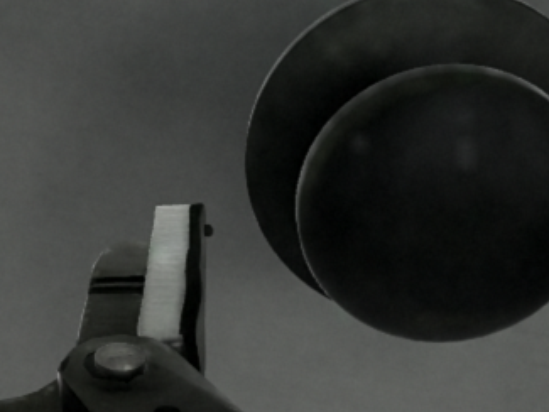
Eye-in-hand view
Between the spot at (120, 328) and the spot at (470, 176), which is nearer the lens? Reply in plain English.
That's the spot at (120, 328).
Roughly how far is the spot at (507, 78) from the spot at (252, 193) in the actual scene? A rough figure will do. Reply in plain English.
Estimated: 2 inches.
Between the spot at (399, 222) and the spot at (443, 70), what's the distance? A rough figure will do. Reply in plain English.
approx 1 inch
